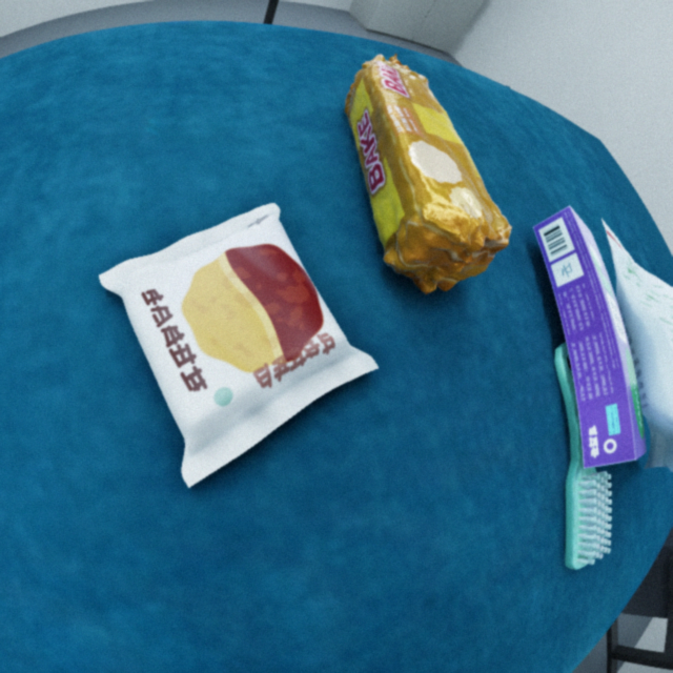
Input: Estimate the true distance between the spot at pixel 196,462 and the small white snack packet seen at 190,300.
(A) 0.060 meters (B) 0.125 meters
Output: A
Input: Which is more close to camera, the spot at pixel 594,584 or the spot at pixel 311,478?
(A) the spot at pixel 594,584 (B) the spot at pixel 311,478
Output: B
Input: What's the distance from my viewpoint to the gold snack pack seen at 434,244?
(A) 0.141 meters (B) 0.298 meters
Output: A
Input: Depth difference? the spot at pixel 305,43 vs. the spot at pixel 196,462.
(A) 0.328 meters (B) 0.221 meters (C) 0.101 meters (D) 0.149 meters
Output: D
